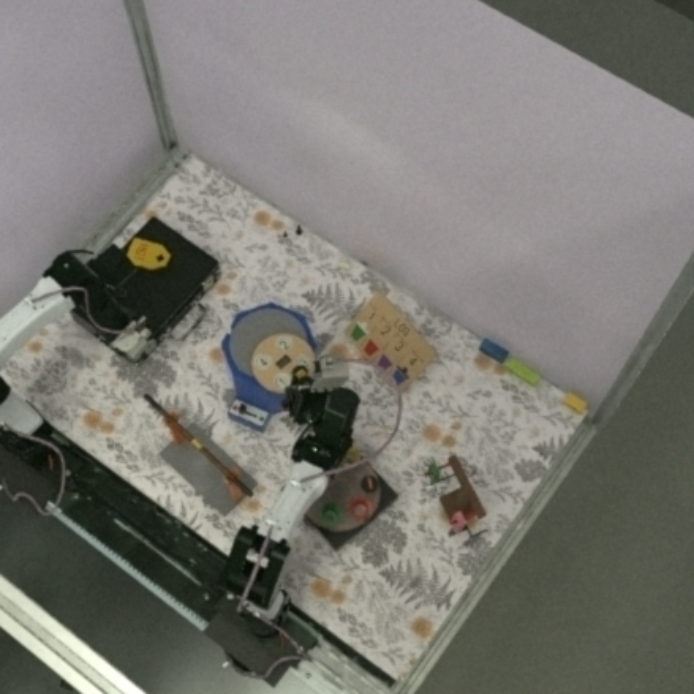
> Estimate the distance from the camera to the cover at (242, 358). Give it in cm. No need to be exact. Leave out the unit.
213
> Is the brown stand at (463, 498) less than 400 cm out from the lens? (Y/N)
Y.
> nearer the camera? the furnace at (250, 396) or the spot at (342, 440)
spot at (342, 440)
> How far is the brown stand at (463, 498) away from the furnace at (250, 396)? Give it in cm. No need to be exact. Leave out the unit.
49
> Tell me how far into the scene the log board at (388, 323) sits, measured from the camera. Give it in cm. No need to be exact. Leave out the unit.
227
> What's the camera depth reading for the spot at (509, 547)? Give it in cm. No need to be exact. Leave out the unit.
216
